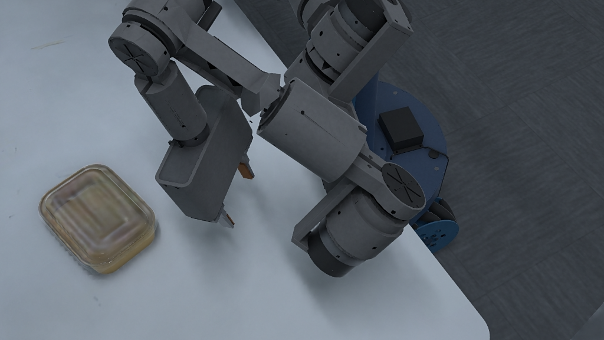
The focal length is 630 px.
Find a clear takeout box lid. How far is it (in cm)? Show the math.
Pixel: (95, 209)
Endpoints: (63, 245), (130, 185)
Apparent size = √((130 − 63)² + (245 − 185)²) = 90 px
True size ≈ 12.5 cm
Distance = focal length × true size / apparent size = 630 × 12.5 / 90 = 87.5 cm
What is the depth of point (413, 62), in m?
2.25
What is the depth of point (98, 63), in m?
1.14
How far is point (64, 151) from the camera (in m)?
1.02
